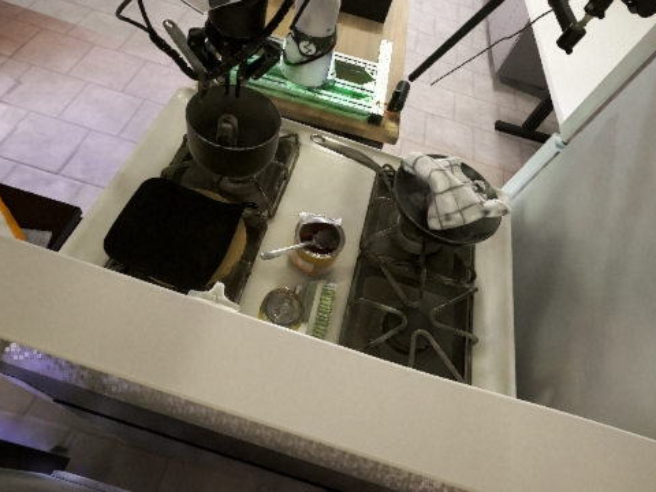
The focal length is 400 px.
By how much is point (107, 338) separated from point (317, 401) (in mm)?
172

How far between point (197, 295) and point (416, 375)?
0.697 feet

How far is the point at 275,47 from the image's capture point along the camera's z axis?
556 mm

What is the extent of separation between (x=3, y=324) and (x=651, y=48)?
925 millimetres

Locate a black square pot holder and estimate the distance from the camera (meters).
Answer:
[151,223], 0.599 meters

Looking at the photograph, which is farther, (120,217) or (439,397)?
(120,217)

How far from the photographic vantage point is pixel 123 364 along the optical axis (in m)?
0.294

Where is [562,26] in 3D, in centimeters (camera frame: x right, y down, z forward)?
(43.7, -41.2, 78.1)

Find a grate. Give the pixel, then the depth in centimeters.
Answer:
(421, 290), 67.9 centimeters

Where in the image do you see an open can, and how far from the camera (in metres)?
(315, 223), 0.693 metres

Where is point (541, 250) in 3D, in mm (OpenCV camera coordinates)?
(394, 9, 769)

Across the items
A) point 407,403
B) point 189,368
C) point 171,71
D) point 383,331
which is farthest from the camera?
point 171,71

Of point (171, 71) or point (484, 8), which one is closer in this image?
point (484, 8)

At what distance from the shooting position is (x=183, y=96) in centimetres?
83.1

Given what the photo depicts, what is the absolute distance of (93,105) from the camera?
1.942 m

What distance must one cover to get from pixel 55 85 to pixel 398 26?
1720 millimetres

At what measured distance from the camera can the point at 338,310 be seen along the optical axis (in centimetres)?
66.6

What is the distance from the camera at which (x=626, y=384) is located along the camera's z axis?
0.511 metres

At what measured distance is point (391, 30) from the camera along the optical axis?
4.915 ft

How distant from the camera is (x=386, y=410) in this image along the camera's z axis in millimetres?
323
